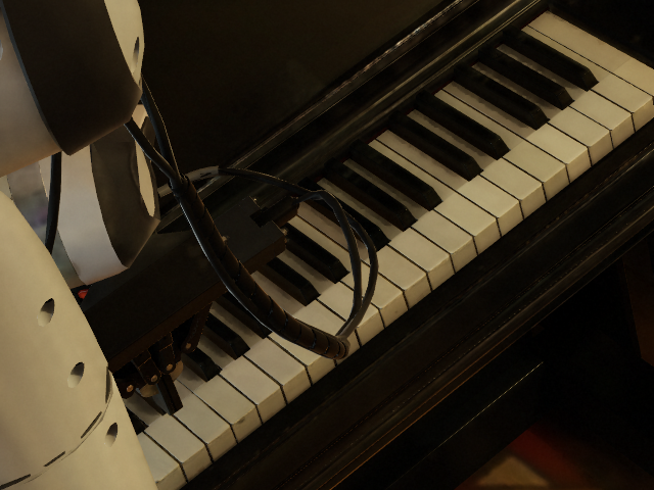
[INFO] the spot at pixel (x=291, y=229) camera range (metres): 1.82
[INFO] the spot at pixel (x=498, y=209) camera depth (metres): 1.79
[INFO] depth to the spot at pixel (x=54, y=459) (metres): 0.94
